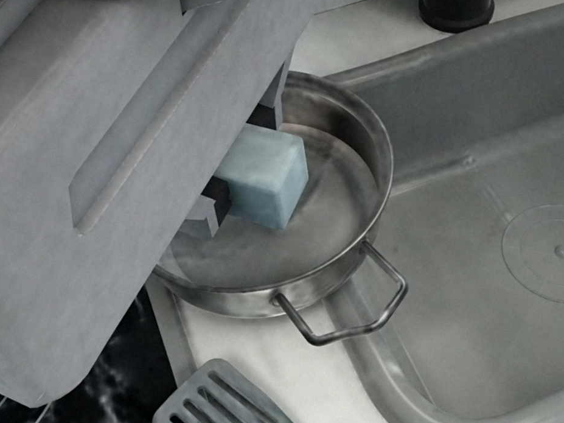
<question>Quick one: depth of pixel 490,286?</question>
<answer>About 33.6cm from the camera.</answer>
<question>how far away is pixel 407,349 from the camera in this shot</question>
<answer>That's 32.0cm.</answer>
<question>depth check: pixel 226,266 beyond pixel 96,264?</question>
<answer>Yes</answer>
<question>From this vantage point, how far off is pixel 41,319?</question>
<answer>The depth is 14.1cm.</answer>
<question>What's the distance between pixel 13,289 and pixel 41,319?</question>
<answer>Roughly 1.4cm.</answer>
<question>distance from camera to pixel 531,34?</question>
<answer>Approximately 34.2cm.</answer>
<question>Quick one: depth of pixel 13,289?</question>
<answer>It's 12.9cm away.</answer>
